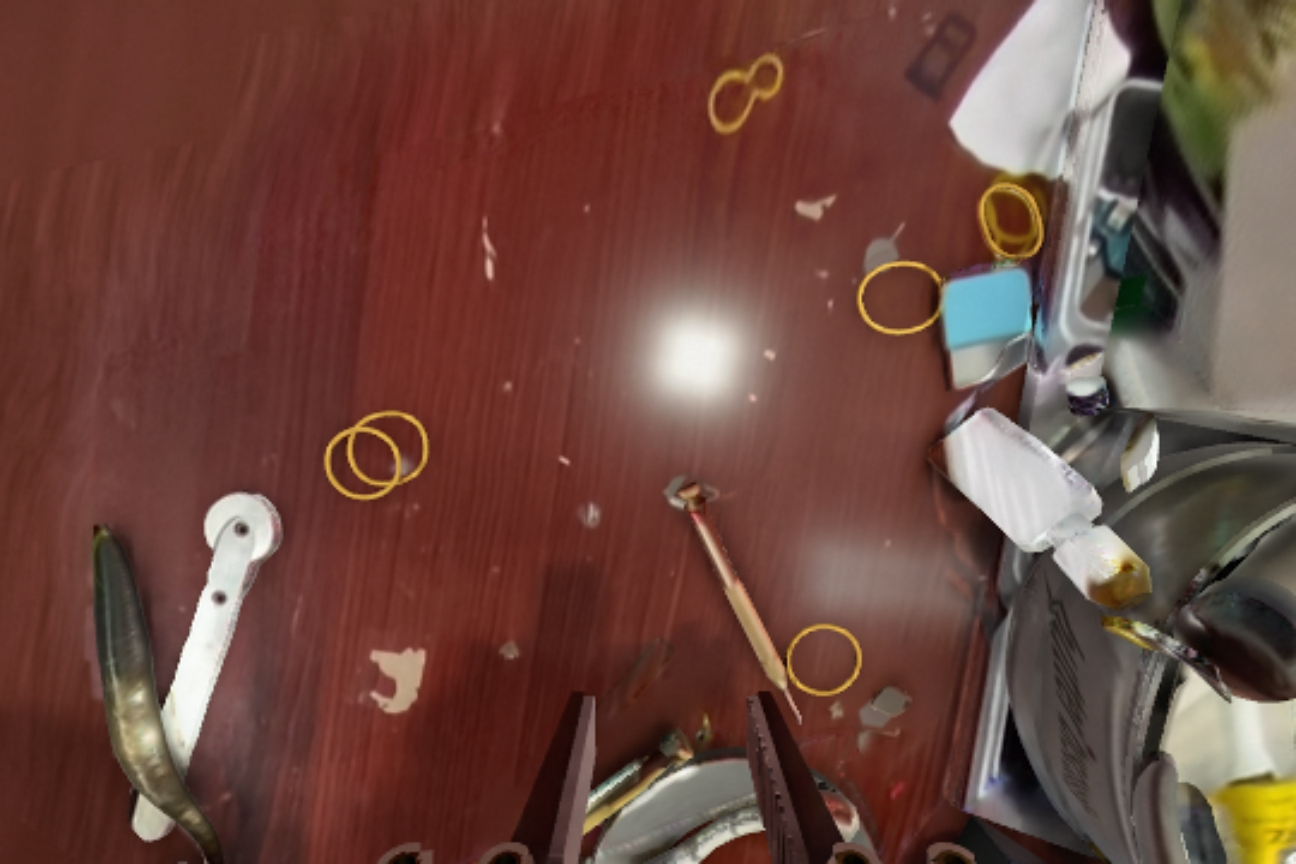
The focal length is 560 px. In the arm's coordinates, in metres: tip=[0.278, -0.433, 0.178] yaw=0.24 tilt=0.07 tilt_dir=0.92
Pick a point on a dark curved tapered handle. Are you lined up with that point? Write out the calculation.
Dark curved tapered handle: pixel (157, 778)
Where the gripper would land: (656, 613)
Gap right in the image ≈ -0.206 m
Gap up in the image ≈ -0.059 m
Image right, in the arm's axes = (cos(yaw), sin(yaw)) = (cos(0.24), sin(0.24)) = (0.971, 0.238)
Image up, in the arm's axes = (-sin(yaw), cos(yaw)) = (-0.238, 0.971)
Move = gap right × image right + gap up × image up = -0.206 × (0.971, 0.238) + (-0.059) × (-0.238, 0.971) = (-0.186, -0.106) m
New position = tip + move = (0.278, -0.433) + (-0.186, -0.106) = (0.092, -0.539) m
Length of the move = √((-0.186)² + (-0.106)²) = 0.214 m
Lined up (within 0.02 m)? 0.214 ≥ 0.02, so no
